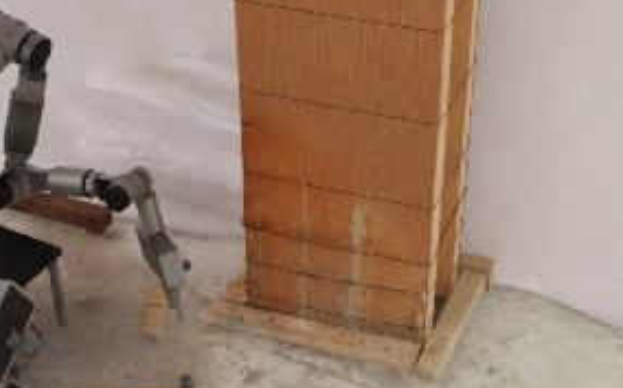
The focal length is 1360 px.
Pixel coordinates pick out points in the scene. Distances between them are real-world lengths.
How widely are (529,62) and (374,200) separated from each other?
438mm

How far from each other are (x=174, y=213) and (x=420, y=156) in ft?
2.922

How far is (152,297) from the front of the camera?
9.854 feet

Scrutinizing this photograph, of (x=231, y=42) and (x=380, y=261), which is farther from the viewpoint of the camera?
(x=231, y=42)

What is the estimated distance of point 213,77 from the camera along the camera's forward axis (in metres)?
3.107

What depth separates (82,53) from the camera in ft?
10.519

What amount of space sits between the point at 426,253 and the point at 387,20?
505 millimetres

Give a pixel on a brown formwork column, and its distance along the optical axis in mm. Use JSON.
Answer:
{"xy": [371, 20], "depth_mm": 2470}

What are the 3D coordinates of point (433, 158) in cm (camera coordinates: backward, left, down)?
(-258.4, -22.9, -6.6)

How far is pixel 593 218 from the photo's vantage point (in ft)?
9.648

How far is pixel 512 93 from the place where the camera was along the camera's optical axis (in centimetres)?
285.1

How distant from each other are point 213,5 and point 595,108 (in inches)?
33.48

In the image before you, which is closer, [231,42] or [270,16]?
[270,16]

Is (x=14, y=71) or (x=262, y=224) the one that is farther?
(x=14, y=71)

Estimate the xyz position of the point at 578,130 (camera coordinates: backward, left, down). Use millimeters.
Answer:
(-2842, -550, -130)

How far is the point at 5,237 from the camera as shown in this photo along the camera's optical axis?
2675mm

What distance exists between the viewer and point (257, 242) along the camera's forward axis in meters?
2.854

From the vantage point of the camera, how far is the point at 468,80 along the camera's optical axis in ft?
8.909
